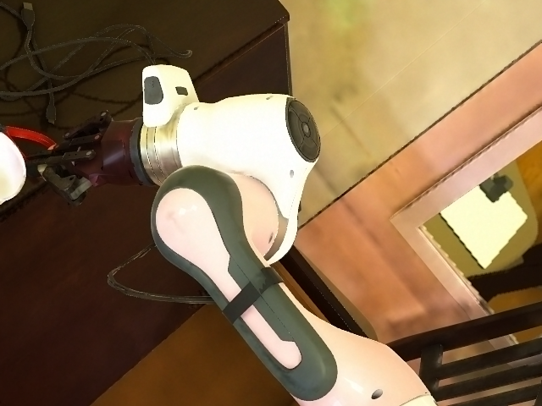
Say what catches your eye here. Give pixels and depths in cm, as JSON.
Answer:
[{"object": "chair", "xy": [529, 315], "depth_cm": 249.7}, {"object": "cable", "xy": [50, 115], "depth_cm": 172.2}]

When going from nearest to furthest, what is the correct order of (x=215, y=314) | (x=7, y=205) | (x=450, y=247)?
(x=7, y=205), (x=215, y=314), (x=450, y=247)

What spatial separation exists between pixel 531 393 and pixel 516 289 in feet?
0.91

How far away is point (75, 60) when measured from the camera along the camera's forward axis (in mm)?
1799

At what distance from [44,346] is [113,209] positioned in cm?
19.1

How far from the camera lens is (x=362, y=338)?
1.40m

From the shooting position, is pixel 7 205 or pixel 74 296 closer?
pixel 7 205

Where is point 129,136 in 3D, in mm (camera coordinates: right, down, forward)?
(-150, -71, 1533)

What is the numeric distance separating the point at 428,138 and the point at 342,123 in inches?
7.32

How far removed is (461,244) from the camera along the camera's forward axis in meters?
2.63

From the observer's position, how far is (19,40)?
5.786ft

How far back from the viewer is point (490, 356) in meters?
2.52

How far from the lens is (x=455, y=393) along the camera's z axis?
2.53 m

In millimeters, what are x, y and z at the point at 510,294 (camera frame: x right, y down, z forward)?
(437, 168, 2628)

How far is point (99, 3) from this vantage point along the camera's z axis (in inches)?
73.36

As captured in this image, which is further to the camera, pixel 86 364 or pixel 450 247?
pixel 450 247

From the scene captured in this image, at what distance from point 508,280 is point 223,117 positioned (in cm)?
125.8

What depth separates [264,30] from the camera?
2.01 metres
